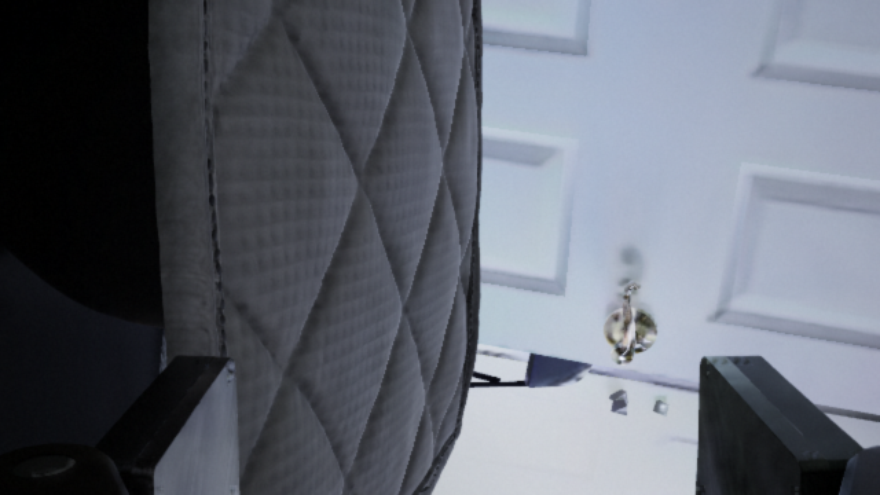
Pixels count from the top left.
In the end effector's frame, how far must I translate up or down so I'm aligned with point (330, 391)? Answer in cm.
Move the gripper 2.7 centimetres down.
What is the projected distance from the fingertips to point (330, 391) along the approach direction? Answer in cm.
Point (330, 391): 9.5 centimetres.
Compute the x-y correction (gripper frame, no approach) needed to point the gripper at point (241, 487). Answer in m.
You'd move 0.042 metres left and 0.034 metres down.
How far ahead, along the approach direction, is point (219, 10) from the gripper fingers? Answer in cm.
Approx. 5.8 centimetres.
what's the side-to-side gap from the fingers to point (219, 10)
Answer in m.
Approximately 0.043 metres left.
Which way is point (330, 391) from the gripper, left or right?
For point (330, 391), it's left.
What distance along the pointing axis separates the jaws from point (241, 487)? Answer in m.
Point (241, 487): 0.058 metres.
